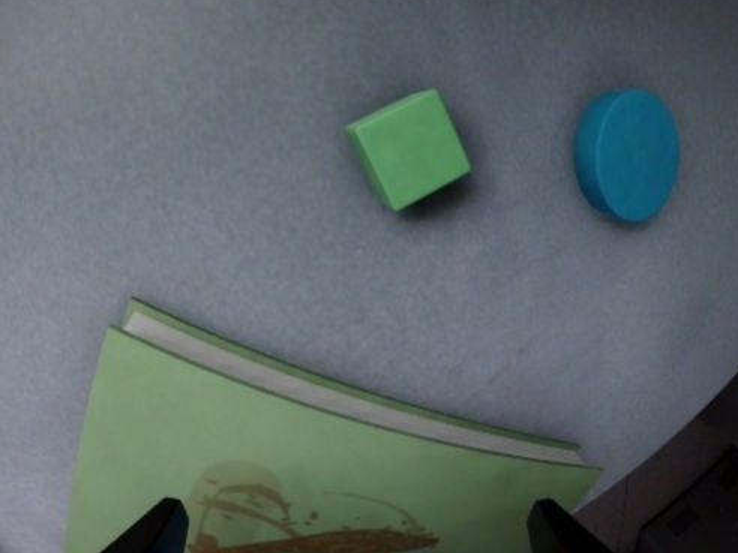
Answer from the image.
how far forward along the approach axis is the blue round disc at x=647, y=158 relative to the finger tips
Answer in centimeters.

The blue round disc at x=647, y=158: 8.2 cm.

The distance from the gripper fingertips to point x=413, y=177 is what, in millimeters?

approx 93 mm

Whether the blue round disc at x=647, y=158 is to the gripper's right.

yes

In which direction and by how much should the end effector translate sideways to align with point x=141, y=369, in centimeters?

6.4 cm left to line up with point x=141, y=369.

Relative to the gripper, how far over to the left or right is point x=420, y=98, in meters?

Best guess: 0.017 m right.

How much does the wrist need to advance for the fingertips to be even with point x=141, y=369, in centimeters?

Estimated 3.3 cm.

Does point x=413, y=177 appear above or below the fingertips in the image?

Point x=413, y=177 appears above the fingertips in the image.

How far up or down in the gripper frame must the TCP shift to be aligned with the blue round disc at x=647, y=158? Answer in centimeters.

Move 8.0 cm up.

